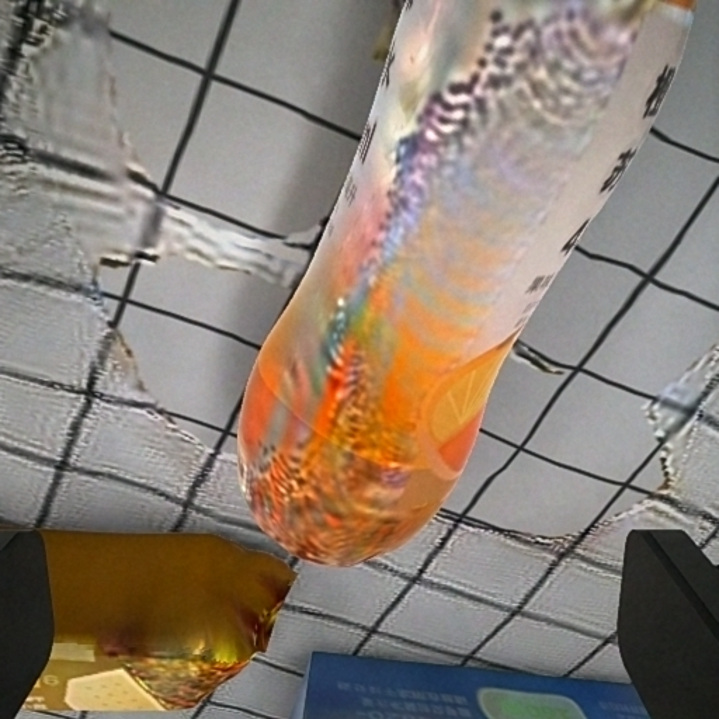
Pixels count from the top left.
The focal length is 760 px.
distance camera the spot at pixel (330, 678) The spot at pixel (330, 678) sits about 0.32 m away.
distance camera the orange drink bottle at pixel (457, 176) The orange drink bottle at pixel (457, 176) sits about 0.15 m away.
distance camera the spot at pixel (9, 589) The spot at pixel (9, 589) sits about 0.10 m away.
